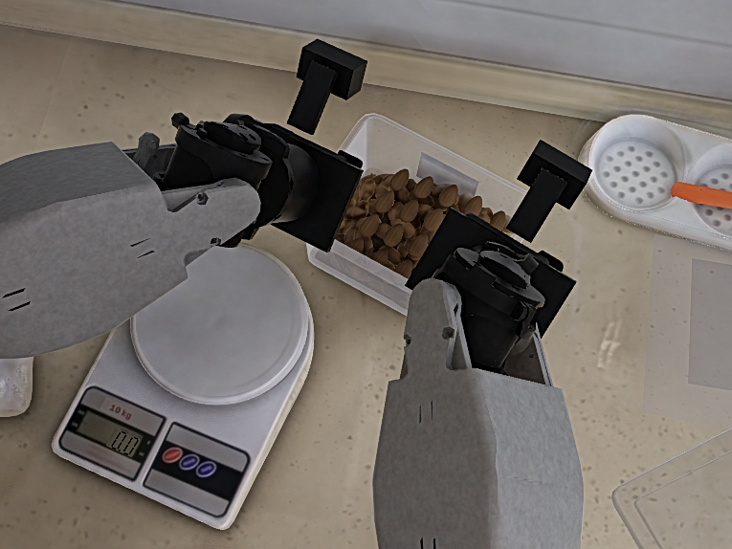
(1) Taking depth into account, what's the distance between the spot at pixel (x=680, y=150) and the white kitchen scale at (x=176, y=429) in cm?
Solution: 51.4
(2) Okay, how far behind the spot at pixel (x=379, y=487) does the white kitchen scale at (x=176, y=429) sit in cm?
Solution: 24.8
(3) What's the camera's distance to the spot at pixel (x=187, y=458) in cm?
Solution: 89.1
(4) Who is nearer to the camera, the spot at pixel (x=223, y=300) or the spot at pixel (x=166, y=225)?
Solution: spot at pixel (x=166, y=225)
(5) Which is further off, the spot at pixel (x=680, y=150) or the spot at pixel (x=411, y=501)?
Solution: spot at pixel (x=680, y=150)
